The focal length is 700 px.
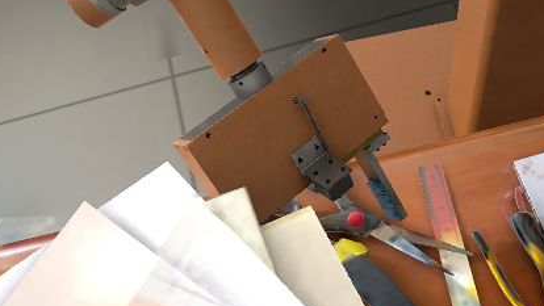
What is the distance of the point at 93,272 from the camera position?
43.4 cm

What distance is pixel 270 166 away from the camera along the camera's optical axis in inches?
22.16

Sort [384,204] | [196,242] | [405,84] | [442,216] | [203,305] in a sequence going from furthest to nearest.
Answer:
[405,84] > [442,216] > [384,204] > [196,242] > [203,305]

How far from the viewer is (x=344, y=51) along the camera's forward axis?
0.582 meters

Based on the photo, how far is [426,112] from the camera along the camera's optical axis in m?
1.374

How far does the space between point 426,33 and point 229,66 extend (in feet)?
3.307

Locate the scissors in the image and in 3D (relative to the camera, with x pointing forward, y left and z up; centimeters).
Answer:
(373, 225), at (67.9, -9.9, -7.0)

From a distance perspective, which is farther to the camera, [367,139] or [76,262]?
[367,139]

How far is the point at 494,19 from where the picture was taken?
0.972 meters

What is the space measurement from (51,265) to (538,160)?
1.573 ft

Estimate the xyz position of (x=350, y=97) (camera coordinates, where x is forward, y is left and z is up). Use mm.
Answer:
(586, -65, 46)

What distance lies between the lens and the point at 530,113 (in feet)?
3.864

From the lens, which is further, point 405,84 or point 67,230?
point 405,84

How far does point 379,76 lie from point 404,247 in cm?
81.5

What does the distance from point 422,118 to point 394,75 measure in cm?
12.0

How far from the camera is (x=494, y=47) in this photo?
1021 millimetres

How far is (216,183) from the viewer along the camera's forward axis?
1.794ft

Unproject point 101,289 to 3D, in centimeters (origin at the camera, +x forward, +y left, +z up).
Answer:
(42.8, 10.4, -8.3)
